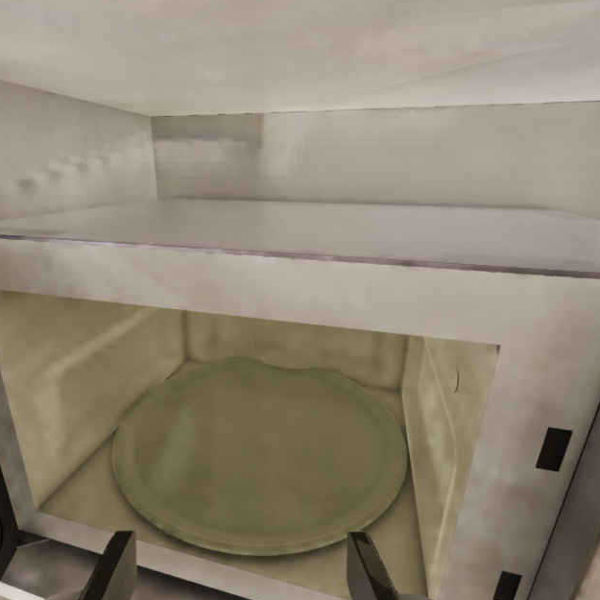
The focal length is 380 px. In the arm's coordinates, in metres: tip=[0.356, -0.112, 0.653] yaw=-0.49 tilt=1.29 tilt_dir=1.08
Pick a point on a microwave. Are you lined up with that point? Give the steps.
Microwave: pixel (284, 461)
Where the gripper would land if lowered straight down: below the image
Gap right in the image ≈ 0.033 m
Gap up in the image ≈ 0.185 m
Image right, in the arm's axes = (cos(yaw), sin(yaw)) = (cos(-0.49), sin(-0.49)) = (0.882, -0.471)
Image up, in the arm's axes = (-sin(yaw), cos(yaw)) = (0.471, 0.882)
Move = gap right × image right + gap up × image up = 0.033 × (0.882, -0.471) + 0.185 × (0.471, 0.882) = (0.116, 0.148) m
New position = tip + move = (0.356, -0.112) + (0.116, 0.148) = (0.472, 0.036) m
Distance to move = √(0.116² + 0.148²) = 0.188 m
Lined up (within 0.02 m)? 0.188 ≥ 0.02, so no
